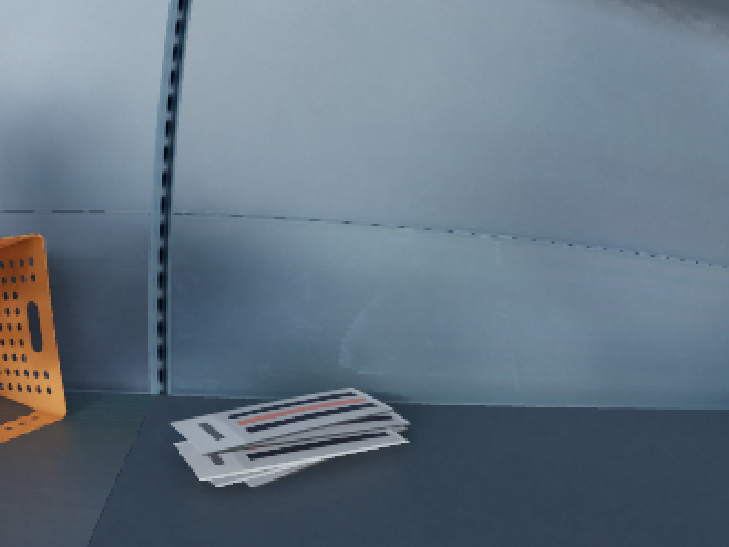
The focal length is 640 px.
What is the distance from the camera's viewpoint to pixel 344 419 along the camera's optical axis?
1.638 feet

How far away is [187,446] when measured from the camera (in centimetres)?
46.7

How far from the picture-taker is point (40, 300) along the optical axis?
52.4 centimetres

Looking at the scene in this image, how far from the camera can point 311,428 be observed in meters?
0.477

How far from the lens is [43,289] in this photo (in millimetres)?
521

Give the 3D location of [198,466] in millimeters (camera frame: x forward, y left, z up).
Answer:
(436, 122, -137)

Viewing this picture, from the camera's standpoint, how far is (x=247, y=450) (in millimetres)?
464

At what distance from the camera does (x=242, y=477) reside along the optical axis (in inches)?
17.24

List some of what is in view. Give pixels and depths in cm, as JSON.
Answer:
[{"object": "flat striped rectangle", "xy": [388, 417], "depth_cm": 53.0}]

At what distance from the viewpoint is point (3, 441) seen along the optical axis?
1.524 ft
